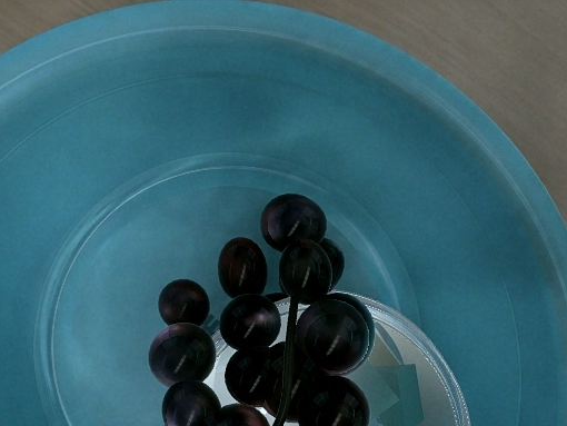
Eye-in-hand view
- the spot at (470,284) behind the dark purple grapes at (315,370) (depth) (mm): 43
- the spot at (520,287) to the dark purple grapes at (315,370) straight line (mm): 69
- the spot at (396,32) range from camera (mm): 262
